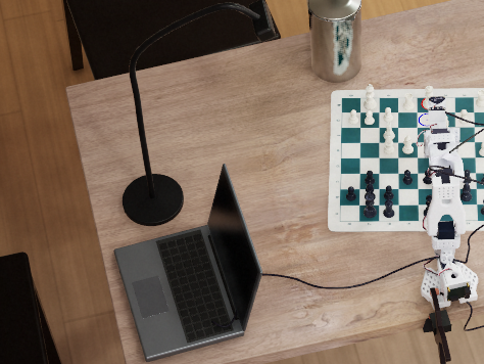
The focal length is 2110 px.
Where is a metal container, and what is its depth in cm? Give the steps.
Location: (328, 56)
Opposite edges: (309, 28), (361, 24)
Size in pixels = sqrt((361 - 309)**2 + (28 - 24)**2) = 52 px
Actual size ~ 10.4 cm
Distance = focal length * actual size / size in pixels = 2110 * 10.4 / 52 = 422.0 cm
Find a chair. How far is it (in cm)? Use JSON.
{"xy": [129, 7], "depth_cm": 483.5}
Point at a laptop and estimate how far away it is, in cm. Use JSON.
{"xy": [180, 317], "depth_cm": 394.9}
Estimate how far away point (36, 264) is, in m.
4.94
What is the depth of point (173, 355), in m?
3.91
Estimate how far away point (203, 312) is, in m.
3.96
